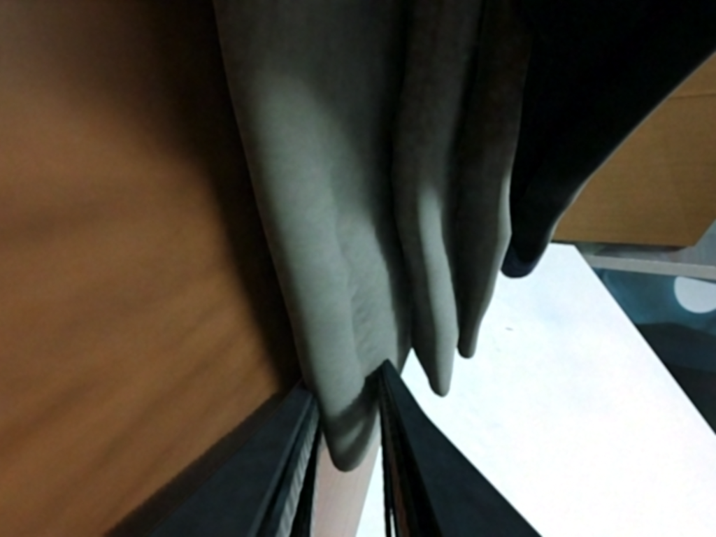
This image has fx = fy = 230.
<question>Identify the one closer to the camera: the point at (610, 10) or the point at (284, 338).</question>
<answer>point at (610, 10)</answer>
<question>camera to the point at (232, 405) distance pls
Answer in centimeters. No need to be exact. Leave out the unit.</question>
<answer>6</answer>
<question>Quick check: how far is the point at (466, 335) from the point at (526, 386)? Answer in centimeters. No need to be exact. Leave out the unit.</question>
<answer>34</answer>
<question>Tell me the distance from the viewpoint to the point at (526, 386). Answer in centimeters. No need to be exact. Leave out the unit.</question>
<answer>34</answer>
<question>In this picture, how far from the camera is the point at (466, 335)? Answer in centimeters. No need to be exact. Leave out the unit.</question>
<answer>10</answer>
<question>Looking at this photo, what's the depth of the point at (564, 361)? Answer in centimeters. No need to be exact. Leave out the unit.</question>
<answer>36</answer>
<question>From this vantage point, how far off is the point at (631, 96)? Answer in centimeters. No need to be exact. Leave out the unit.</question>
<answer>4</answer>
